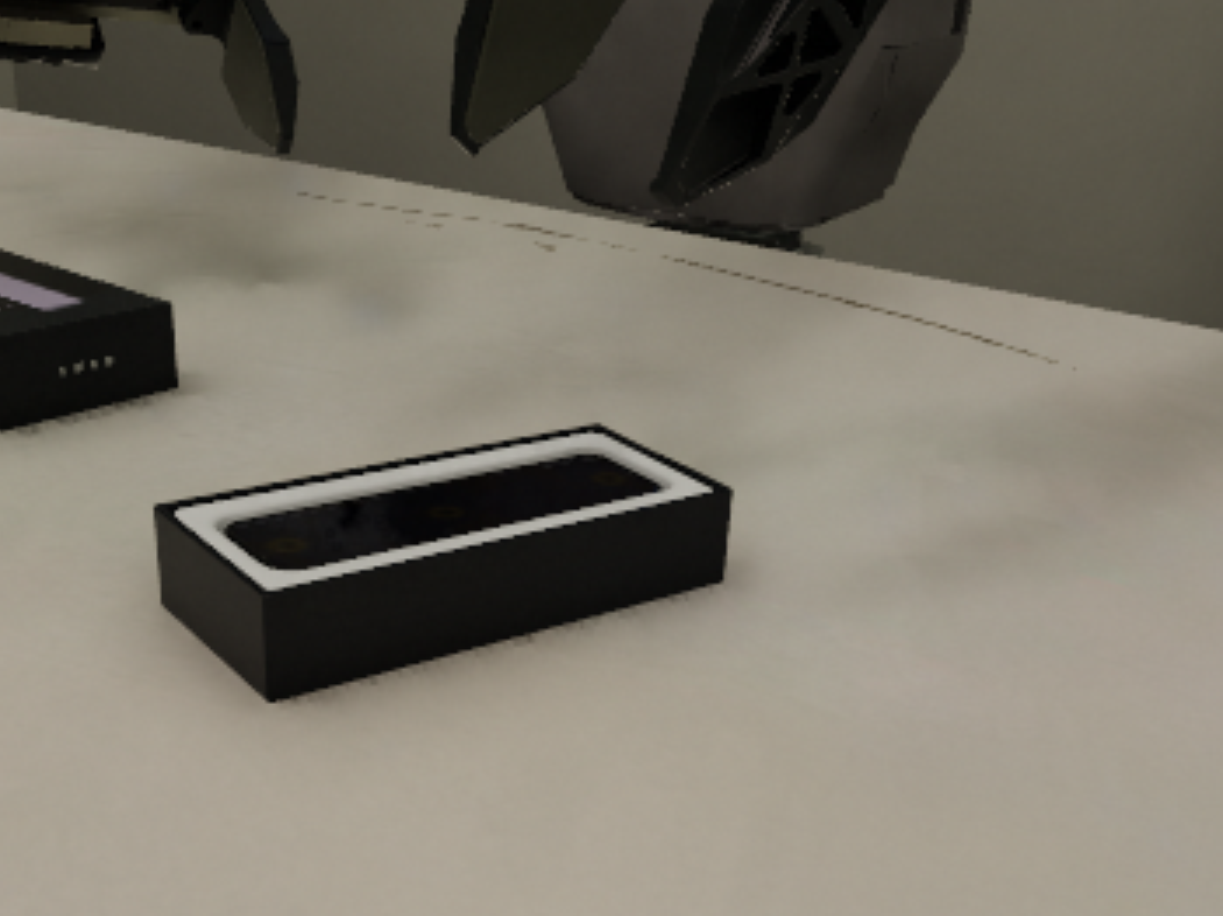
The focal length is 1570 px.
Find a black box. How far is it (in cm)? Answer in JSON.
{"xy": [351, 631], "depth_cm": 27.3}
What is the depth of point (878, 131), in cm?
69.5
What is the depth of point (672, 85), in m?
0.680
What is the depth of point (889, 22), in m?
0.645
